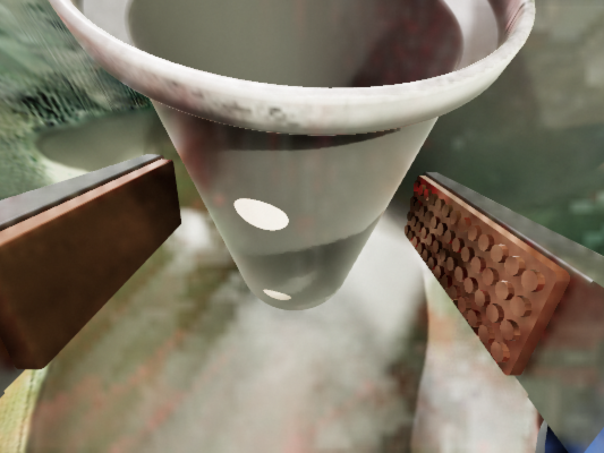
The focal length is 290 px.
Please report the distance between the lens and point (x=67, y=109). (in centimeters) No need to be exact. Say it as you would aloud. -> sixteen centimetres
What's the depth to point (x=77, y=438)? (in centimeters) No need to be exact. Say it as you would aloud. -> fourteen centimetres
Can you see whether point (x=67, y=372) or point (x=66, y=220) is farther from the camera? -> point (x=67, y=372)
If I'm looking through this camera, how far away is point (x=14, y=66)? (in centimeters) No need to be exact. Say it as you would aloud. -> thirteen centimetres
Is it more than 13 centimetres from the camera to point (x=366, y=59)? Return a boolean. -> false
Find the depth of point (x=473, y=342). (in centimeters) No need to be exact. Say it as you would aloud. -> sixteen centimetres
